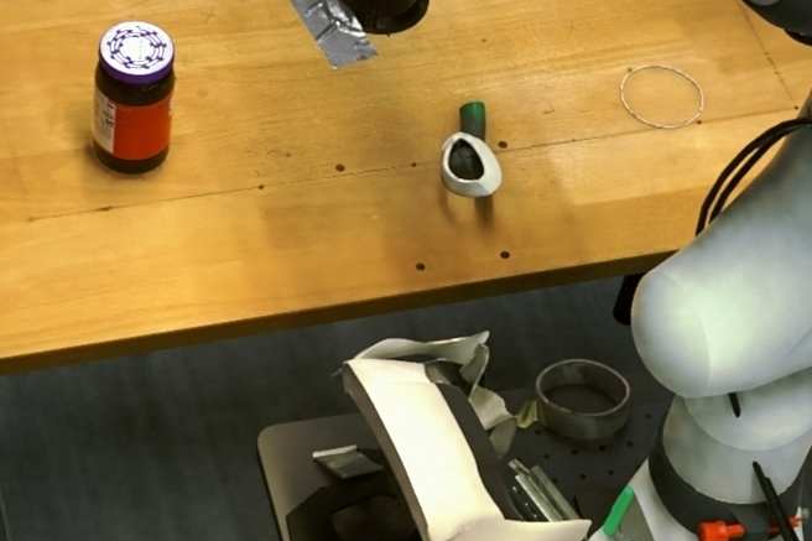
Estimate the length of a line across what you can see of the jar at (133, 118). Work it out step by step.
Actual size ~ 7.1 cm
Opposite edges: (91, 115), (171, 122)
Size in the image = sqrt((171 - 91)**2 + (122 - 115)**2) = 80 px
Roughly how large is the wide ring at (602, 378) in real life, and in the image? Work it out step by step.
Actual size ~ 8.1 cm
Opposite edges: (534, 389), (628, 407)
Size in the image = sqrt((628 - 534)**2 + (407 - 389)**2) = 96 px
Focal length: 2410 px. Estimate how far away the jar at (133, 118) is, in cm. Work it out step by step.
Distance = focal length * actual size / size in the image = 2410 * 7.1 / 80 = 213.9 cm
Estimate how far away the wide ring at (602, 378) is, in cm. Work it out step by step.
Distance = focal length * actual size / size in the image = 2410 * 8.1 / 96 = 203.3 cm
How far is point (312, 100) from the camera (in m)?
2.256
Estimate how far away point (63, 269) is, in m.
2.112
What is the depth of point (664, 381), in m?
1.686
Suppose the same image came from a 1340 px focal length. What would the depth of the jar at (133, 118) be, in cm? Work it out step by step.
Distance = focal length * actual size / size in the image = 1340 * 7.1 / 80 = 118.9 cm
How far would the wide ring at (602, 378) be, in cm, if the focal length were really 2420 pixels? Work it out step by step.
Distance = focal length * actual size / size in the image = 2420 * 8.1 / 96 = 204.2 cm
